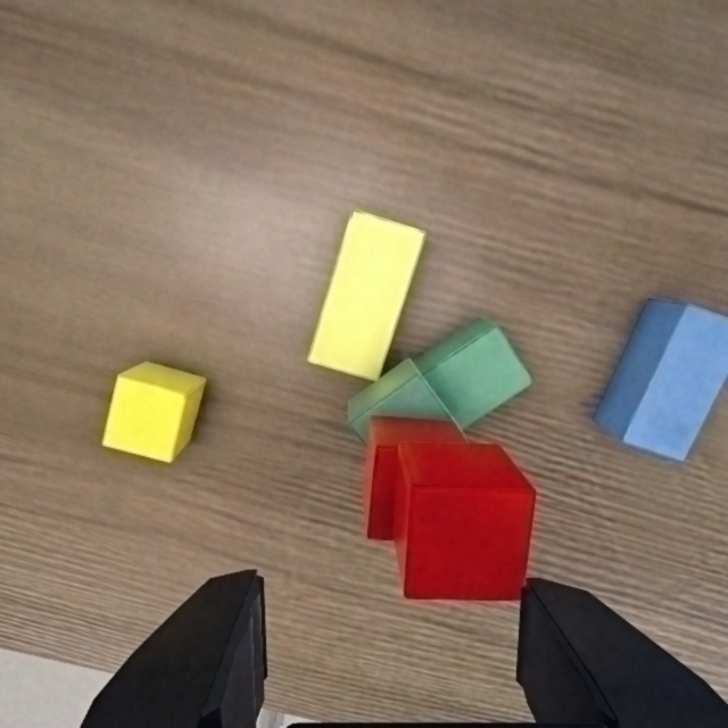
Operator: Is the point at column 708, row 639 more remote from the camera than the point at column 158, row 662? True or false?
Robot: True.
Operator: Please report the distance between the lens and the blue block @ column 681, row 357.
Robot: About 203 millimetres from the camera.
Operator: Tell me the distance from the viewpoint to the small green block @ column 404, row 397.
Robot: Approximately 172 millimetres.
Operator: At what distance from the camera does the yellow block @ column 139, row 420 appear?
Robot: About 204 millimetres from the camera.
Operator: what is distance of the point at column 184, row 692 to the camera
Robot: Estimated at 69 millimetres.
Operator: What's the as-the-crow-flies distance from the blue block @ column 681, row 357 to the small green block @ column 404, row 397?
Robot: Straight line: 117 millimetres.
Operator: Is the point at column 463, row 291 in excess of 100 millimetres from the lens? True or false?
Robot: True.
